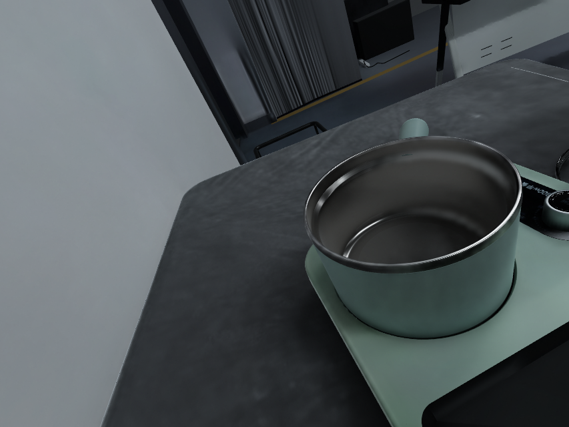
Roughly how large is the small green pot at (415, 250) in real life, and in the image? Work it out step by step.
True size ~ 15.2 cm
Edge pixels: (335, 289), (520, 174)
Size in the image = sqrt((520 - 335)**2 + (289 - 174)**2) = 218 px
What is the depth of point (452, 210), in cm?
30.9
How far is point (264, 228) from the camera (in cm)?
51.8
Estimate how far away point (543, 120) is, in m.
0.461
